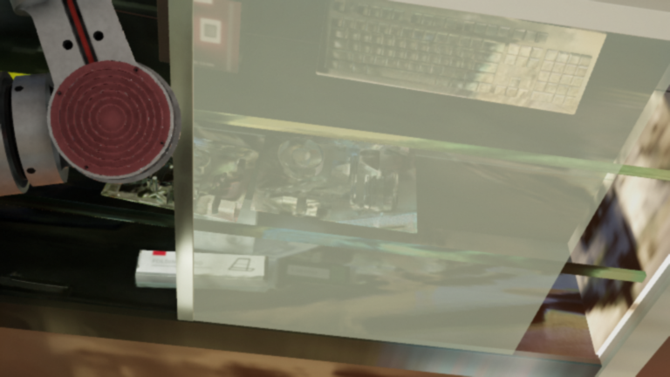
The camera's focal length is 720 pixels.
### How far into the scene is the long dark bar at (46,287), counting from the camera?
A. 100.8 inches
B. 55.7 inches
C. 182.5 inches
B. 55.7 inches

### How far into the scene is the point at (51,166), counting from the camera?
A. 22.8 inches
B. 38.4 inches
A. 22.8 inches

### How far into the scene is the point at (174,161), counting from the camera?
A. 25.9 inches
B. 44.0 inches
B. 44.0 inches

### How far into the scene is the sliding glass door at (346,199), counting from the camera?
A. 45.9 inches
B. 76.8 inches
A. 45.9 inches

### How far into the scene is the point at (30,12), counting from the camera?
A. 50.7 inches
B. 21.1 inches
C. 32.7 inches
B. 21.1 inches

